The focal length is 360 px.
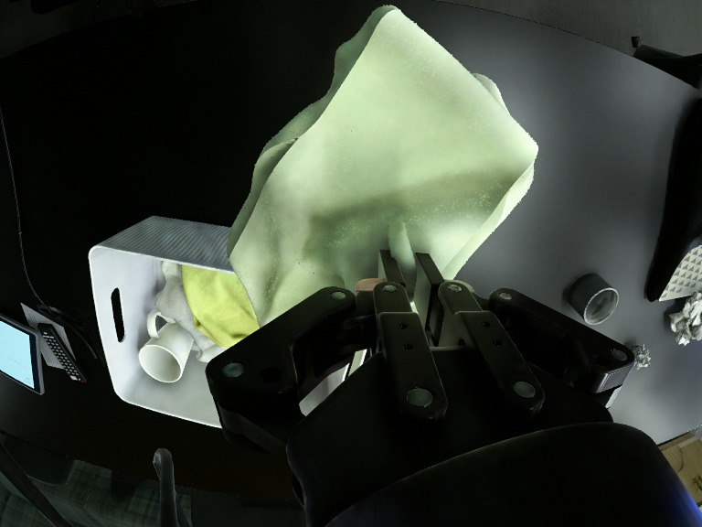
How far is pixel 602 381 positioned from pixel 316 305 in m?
0.092

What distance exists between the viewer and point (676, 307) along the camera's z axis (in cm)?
66.6

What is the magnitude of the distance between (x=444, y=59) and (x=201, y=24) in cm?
45.5

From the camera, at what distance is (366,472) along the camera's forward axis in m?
0.061

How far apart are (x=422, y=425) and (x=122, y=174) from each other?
0.614 m

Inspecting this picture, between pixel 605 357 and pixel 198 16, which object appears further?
pixel 198 16

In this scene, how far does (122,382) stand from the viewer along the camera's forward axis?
1.655 feet

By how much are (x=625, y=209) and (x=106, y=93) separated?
94.4 centimetres

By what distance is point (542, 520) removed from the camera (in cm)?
2.8

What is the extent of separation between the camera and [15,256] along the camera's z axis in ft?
1.826

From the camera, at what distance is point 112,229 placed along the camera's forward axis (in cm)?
54.4

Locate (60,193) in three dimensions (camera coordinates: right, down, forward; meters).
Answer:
(-0.536, -0.129, 0.508)

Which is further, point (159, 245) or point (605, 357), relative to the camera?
point (159, 245)

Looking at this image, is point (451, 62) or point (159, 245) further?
point (159, 245)

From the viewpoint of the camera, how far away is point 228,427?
0.086 meters

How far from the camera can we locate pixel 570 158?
511 millimetres

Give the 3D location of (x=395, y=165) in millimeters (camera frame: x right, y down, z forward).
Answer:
(22, -48, 170)
